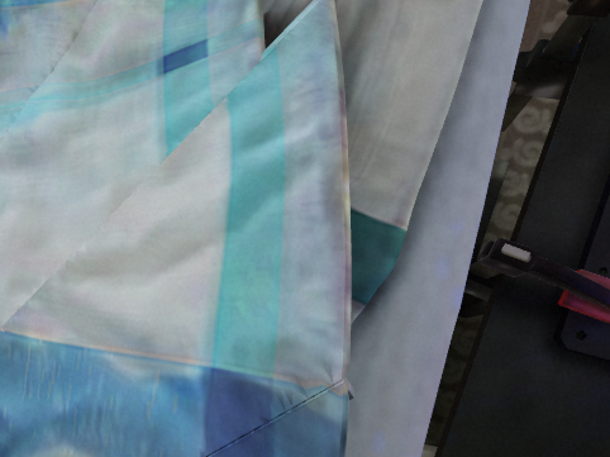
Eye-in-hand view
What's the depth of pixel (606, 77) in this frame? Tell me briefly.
471 mm from the camera.
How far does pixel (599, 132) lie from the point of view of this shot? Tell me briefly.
Pixel (599, 132) sits about 460 mm away.
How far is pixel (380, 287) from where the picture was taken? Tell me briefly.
The depth is 224 mm.
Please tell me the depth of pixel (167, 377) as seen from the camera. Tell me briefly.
About 156 mm.
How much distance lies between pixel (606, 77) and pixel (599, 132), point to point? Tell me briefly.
They're about 43 mm apart.
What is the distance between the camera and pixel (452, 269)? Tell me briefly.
It's about 239 mm away.
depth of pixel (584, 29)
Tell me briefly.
Roughly 486 mm from the viewpoint.
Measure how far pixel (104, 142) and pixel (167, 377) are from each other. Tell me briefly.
The distance is about 108 mm.
